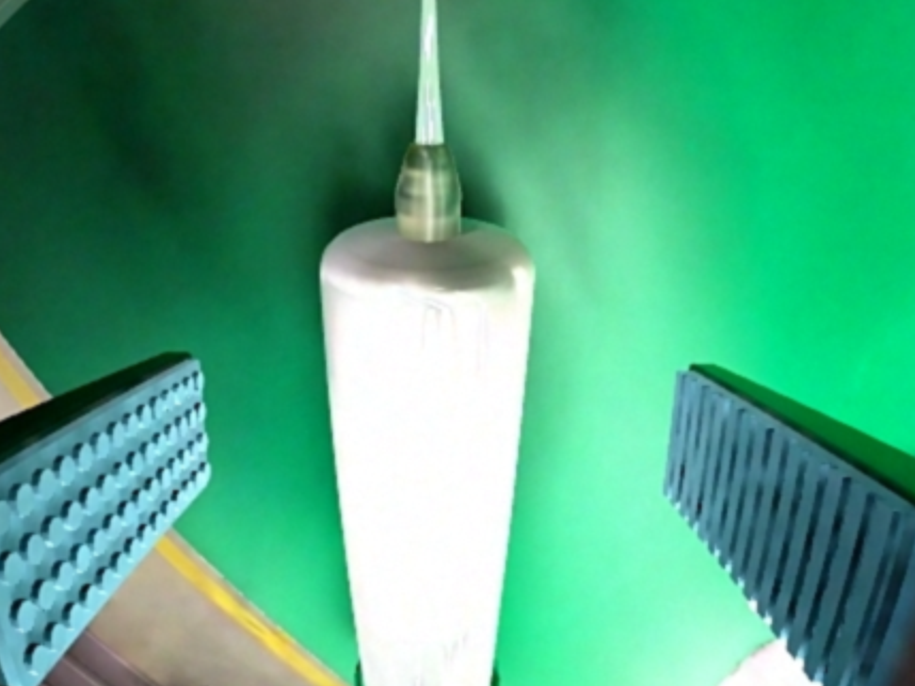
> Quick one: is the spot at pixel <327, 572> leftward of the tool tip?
yes
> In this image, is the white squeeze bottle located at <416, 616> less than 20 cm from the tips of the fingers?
yes
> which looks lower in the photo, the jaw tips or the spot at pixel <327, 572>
the spot at pixel <327, 572>
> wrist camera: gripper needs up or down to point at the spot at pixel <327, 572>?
down
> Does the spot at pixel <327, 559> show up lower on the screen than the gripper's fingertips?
yes
